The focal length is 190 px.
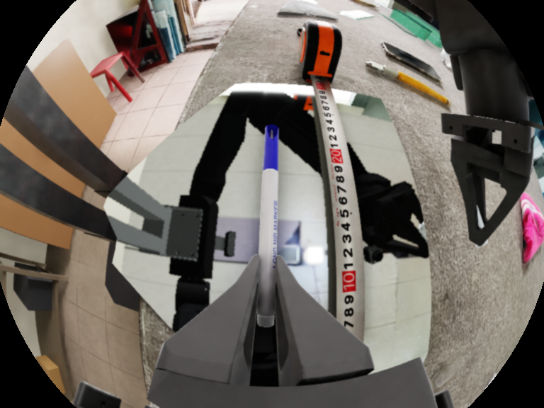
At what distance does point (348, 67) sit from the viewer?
0.711ft

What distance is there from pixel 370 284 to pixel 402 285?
3.1 centimetres

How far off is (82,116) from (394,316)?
164.2 centimetres

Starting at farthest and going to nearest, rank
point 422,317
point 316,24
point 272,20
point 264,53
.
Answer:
point 272,20
point 264,53
point 316,24
point 422,317

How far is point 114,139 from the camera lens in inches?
42.40

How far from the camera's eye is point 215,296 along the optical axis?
113mm

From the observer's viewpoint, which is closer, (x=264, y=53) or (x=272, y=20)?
(x=264, y=53)

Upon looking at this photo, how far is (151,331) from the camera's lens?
10.3cm

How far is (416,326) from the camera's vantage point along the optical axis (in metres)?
0.10

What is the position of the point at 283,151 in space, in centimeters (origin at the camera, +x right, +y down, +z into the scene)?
(0.9, -4.2, 15.3)

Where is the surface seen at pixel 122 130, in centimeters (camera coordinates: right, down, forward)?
(-113.4, -55.8, 110.4)

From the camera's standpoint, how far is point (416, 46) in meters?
0.33

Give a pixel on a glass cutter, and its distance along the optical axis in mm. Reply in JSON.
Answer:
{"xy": [423, 88], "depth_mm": 211}

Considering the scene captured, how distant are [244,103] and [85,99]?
147.9 centimetres

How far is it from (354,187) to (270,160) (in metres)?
0.07

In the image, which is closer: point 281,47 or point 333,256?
point 333,256

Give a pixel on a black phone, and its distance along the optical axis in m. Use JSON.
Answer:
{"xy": [428, 71], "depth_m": 0.245}

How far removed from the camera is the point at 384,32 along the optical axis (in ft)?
1.08

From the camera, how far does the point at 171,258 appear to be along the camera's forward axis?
120 millimetres
